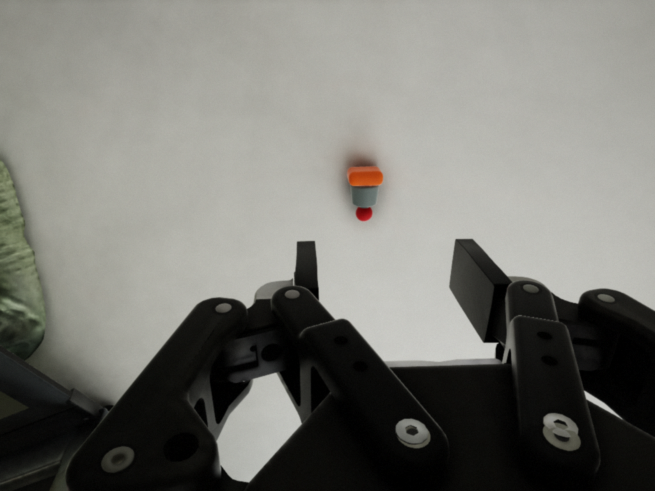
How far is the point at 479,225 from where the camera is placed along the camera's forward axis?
0.271m

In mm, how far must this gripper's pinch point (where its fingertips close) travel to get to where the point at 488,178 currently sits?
121

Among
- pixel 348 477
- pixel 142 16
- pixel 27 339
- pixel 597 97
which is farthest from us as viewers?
pixel 27 339

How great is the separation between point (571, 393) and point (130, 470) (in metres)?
0.078

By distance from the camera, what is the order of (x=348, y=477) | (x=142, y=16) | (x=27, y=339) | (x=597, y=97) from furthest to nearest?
1. (x=27, y=339)
2. (x=597, y=97)
3. (x=142, y=16)
4. (x=348, y=477)

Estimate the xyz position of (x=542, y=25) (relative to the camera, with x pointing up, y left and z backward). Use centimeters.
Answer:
(11.3, -11.0, -22.6)

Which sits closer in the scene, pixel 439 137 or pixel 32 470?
pixel 439 137

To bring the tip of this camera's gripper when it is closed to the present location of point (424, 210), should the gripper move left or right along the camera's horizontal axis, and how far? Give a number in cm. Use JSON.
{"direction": "right", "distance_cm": 3.7}

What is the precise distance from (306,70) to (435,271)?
0.475ft

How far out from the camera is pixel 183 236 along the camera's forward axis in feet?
0.871

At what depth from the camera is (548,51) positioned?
0.231 metres

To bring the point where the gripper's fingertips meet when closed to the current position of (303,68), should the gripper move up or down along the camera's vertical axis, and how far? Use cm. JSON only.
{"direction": "up", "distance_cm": 9.8}

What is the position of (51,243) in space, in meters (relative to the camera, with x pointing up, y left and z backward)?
(0.001, 0.166, -0.264)

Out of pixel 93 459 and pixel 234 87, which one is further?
pixel 234 87

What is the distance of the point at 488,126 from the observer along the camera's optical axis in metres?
0.246

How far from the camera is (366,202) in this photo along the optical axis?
0.245 m

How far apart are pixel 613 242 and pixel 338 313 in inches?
7.16

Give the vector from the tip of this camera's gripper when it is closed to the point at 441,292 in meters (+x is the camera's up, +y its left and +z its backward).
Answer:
(-0.026, -0.054, -0.117)

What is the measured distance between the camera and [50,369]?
302 millimetres

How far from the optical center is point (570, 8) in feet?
0.733

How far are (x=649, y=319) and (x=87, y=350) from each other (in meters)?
0.310

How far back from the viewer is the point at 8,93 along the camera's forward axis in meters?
0.229

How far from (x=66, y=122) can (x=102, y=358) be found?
0.157m

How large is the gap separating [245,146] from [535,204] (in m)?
0.176

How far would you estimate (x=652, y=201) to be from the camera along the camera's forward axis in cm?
26.9

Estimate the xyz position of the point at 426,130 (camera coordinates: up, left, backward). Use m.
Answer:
(0.064, -0.056, -0.246)

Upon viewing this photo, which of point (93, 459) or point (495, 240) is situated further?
point (495, 240)
